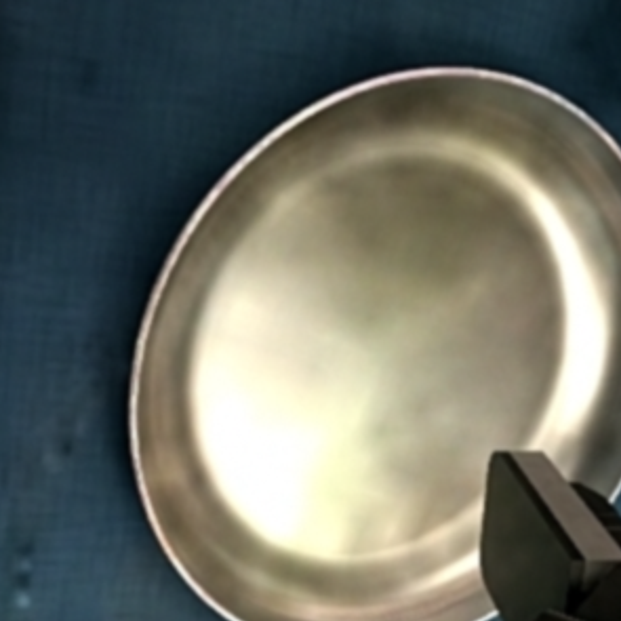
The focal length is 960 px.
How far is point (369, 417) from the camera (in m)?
0.233
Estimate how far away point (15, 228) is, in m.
0.193
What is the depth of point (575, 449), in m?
0.252
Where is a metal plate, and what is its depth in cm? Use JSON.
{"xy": [478, 272], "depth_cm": 22.9}
